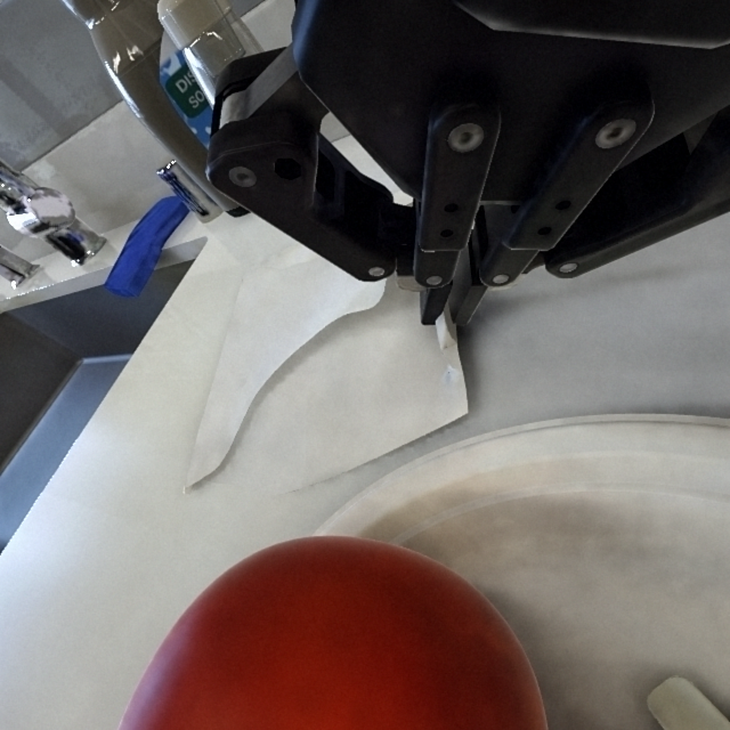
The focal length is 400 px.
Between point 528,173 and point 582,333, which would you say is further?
point 582,333

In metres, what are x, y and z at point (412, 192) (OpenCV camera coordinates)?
(0.011, -0.040, 0.093)

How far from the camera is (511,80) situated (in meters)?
0.066

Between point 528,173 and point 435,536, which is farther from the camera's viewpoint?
point 435,536

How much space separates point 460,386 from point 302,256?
0.158 metres

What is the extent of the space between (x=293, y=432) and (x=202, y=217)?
0.301 metres

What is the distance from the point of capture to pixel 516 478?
0.354ft

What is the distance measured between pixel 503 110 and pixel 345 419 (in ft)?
0.400

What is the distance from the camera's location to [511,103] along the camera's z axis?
70mm

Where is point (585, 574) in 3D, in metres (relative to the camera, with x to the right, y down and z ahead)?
(0.057, 0.054, 0.103)

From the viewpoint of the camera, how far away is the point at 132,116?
0.393 meters

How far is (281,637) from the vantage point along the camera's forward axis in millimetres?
61

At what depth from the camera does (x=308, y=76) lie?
0.220 ft

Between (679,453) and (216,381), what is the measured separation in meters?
0.209

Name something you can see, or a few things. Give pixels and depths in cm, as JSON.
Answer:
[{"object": "blue sponge", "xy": [170, 213], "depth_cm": 42.2}, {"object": "paper towel", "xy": [318, 339], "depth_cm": 20.3}]

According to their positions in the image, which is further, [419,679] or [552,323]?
[552,323]

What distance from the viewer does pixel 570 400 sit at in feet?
0.434

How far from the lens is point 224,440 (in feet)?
0.639
